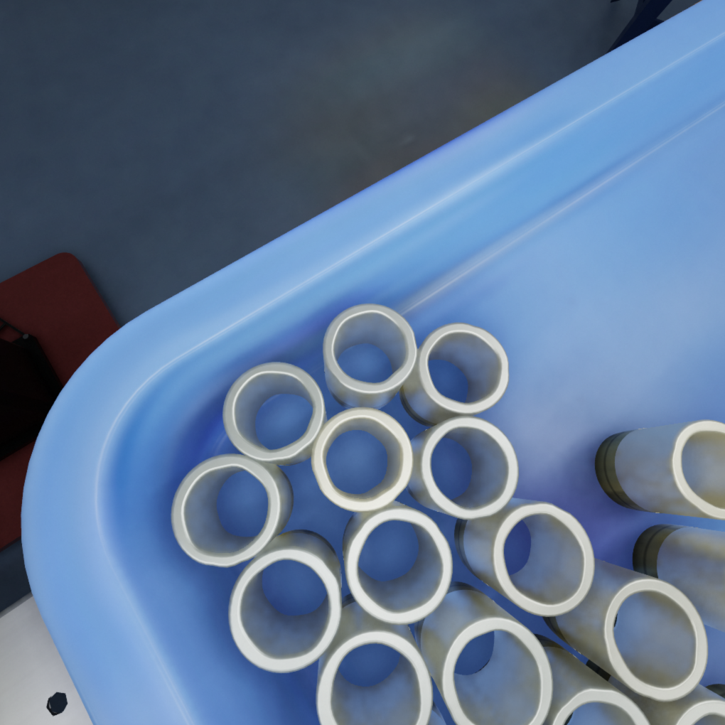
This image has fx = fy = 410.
Is the sleeve at pixel (493, 474) more than 0.08 meters from where the picture was taken?
Options: Yes | No

Yes

What's the depth to the surface at (337, 401)?
Options: 0.258 meters | 0.122 meters | 0.178 meters

0.122 meters

Not the pixel distance, the real one: how far is the surface at (163, 2) from the sleeve at pixel (493, 474)?
Options: 1.527 meters | 16.173 meters | 3.354 meters | 7.365 meters

1.527 meters

distance from the surface at (337, 401) to the surface at (141, 634)?
Options: 0.069 meters | 0.133 meters | 0.256 meters | 0.036 meters

0.069 meters

Is the surface at (163, 2) farther from the camera than the surface at (141, 634), or is it the other way around?
Options: the surface at (141, 634) | the surface at (163, 2)

the surface at (163, 2)

